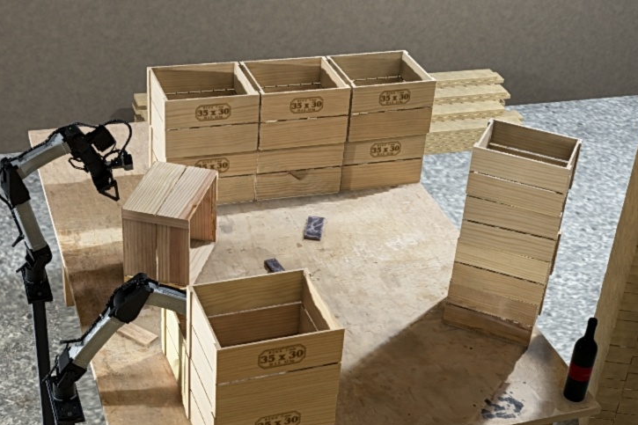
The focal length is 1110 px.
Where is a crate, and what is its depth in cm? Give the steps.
Position in the image: (240, 366)
Edge pixels: (256, 275), (275, 407)
Size in the image = sqrt((275 - 256)^2 + (407 - 275)^2) = 133 px
Real size: about 37.9 cm
Distance = focal length * real size / size in the image = 1110 * 37.9 / 133 = 316.3 cm
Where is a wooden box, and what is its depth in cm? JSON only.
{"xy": [166, 222], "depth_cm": 365.3}
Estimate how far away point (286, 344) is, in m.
2.908
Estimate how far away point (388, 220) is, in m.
4.342
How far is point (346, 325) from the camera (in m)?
3.749
